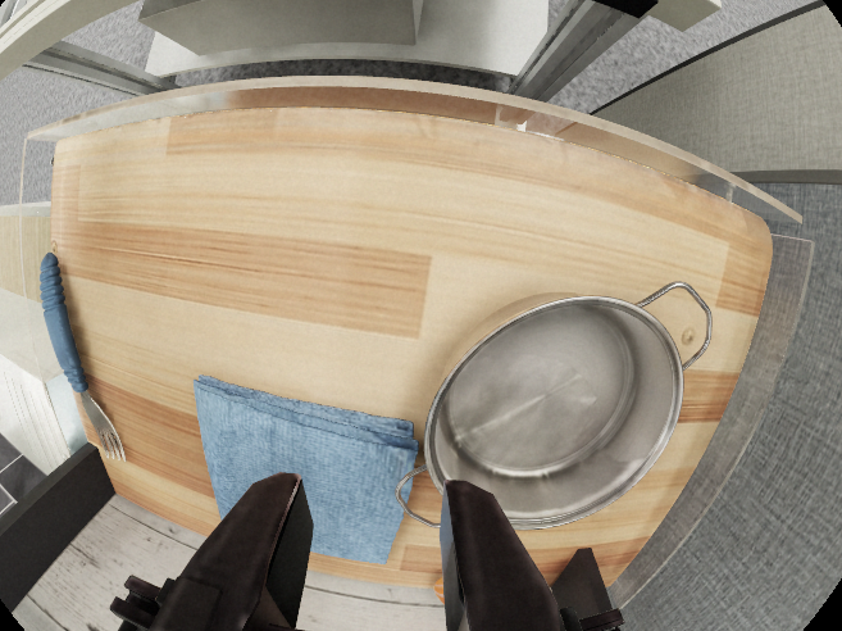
### Is the fork found on the right side of the jaws from the camera's view? Reply YES or NO.
NO

### Is the silver metal pot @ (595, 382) sitting left or right of the fingertips?
Easy: right.

### How far should you strafe to line up with point (326, 435)? Roughly is fine.
It comes to 0.03 metres to the left.

